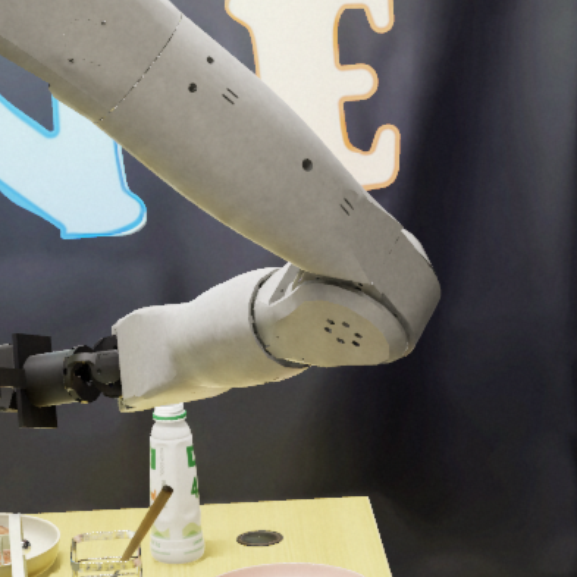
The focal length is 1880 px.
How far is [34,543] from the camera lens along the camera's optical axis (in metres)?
2.366

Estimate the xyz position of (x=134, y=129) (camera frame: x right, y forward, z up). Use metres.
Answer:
(-0.122, 1.485, 0.125)

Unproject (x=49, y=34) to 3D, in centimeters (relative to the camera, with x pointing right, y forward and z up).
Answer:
(-18.4, 144.5, 19.6)

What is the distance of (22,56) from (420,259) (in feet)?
1.250

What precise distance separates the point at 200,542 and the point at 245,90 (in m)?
0.930

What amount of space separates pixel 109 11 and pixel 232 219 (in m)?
0.200

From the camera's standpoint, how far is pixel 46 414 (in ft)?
6.712

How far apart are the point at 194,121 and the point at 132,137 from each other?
53 mm

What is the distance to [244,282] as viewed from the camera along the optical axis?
172.9cm

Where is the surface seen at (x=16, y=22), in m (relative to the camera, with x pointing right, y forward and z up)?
(-0.209, 1.440, 0.204)

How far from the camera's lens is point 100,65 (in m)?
1.456

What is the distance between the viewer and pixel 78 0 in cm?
143.9

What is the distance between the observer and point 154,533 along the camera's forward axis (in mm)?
2290

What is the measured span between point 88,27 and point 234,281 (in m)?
0.375

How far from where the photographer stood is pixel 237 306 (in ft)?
5.628

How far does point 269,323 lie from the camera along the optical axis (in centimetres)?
166.9

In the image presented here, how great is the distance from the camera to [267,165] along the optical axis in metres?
1.498
